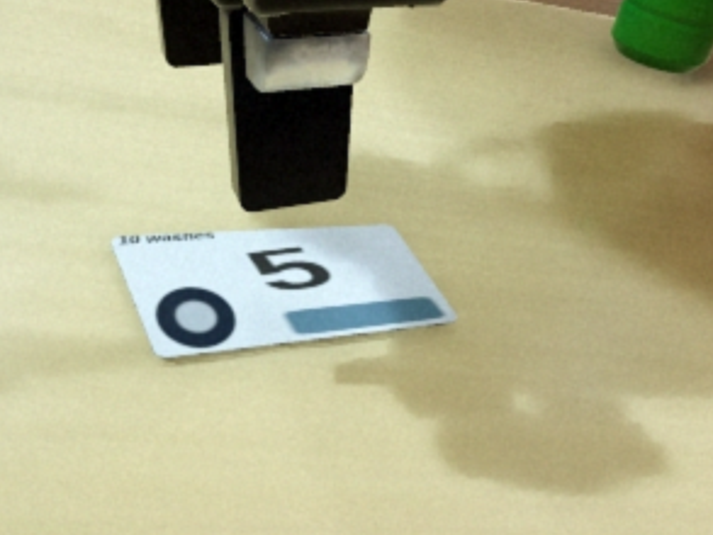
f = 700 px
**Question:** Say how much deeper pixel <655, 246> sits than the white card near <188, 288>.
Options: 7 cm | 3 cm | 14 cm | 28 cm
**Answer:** 7 cm

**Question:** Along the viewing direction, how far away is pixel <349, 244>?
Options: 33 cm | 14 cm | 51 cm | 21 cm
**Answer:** 21 cm

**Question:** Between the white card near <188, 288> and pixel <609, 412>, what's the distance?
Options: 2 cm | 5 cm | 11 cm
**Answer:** 11 cm

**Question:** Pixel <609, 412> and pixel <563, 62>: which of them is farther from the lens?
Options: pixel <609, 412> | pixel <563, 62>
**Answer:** pixel <563, 62>

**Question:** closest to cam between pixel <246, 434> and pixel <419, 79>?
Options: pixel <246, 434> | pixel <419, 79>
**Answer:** pixel <246, 434>

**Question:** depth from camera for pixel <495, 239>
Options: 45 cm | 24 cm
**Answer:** 24 cm

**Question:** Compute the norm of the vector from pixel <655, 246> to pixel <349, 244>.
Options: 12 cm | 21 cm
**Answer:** 12 cm

